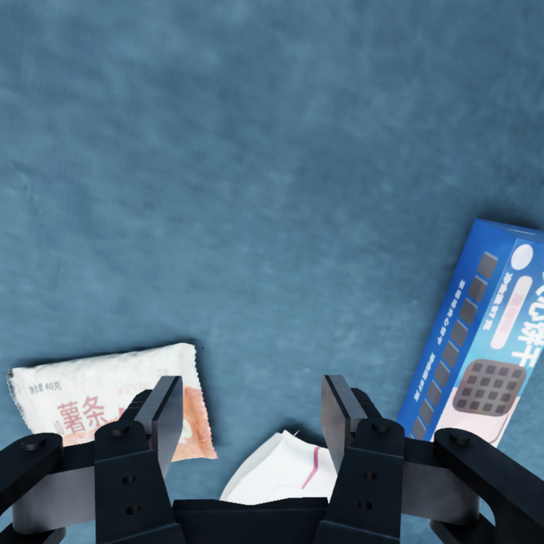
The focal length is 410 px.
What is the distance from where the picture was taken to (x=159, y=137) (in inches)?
9.83

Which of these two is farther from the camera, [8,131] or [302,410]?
[302,410]

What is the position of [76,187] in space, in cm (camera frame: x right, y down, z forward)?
(-12.2, -5.3, 25.7)

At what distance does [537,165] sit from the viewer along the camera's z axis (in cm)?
27.1

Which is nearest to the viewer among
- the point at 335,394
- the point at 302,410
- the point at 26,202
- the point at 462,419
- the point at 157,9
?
the point at 335,394

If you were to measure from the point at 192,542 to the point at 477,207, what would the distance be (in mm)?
274

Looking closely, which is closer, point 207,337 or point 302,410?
point 207,337

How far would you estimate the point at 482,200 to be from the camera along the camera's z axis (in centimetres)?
27.8

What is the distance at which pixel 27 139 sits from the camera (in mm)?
245

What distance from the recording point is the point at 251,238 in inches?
10.89

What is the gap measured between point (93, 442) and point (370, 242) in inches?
8.60

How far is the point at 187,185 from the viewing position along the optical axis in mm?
261

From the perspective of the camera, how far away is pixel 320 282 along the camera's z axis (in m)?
0.292

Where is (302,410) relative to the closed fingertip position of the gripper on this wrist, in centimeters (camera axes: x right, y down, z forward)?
(3.1, 6.4, 18.2)

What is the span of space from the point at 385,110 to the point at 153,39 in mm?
142

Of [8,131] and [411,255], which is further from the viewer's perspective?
[411,255]

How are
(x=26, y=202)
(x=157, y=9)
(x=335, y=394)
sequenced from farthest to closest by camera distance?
(x=26, y=202), (x=157, y=9), (x=335, y=394)

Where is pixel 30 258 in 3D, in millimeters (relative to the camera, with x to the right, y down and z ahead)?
(-160, -9, 271)

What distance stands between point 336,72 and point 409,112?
2.05 inches

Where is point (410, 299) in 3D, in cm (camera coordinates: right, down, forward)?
(10.1, 2.0, 30.1)

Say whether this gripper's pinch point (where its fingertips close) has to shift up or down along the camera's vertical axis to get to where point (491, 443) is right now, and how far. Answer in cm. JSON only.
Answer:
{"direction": "down", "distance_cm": 7.4}

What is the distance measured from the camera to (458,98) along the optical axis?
0.253 metres

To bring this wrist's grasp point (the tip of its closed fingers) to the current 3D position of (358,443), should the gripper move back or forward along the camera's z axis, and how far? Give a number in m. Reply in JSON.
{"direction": "back", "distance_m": 0.048}

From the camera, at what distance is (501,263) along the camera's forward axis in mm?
248

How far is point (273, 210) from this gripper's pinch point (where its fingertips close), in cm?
15.1

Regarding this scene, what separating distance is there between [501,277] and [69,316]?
28.4cm

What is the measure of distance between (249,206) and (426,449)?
192 millimetres
